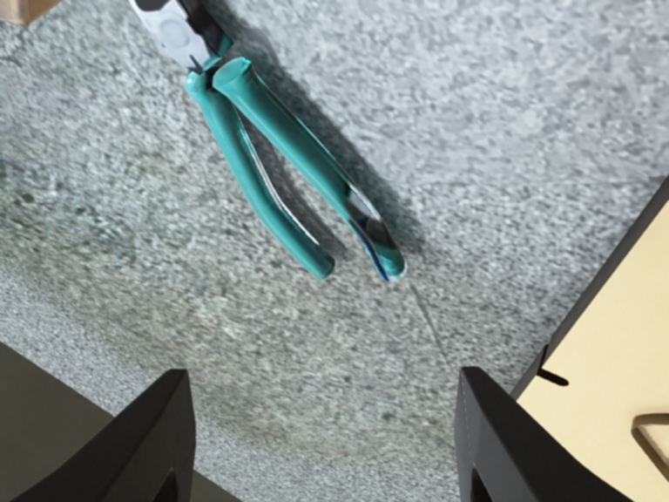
The axial distance from the jaws to the teal handled pliers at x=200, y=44 is 18.8 centimeters.
Between point x=371, y=299 and point x=114, y=295, my fingertips are closest to point x=371, y=299.
To line the gripper up with the teal handled pliers, it needs to move 4.7 centimeters left.
Distance from the fingertips to point x=170, y=139: 25.7 centimeters.
